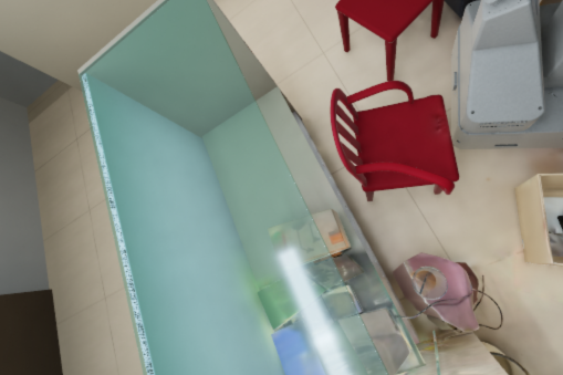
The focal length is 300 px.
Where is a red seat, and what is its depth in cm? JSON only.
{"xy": [397, 128], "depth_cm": 116.7}
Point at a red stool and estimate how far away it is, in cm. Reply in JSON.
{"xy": [403, 1], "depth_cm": 125.6}
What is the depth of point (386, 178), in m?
1.147
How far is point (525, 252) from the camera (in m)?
1.177
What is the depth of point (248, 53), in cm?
112.1
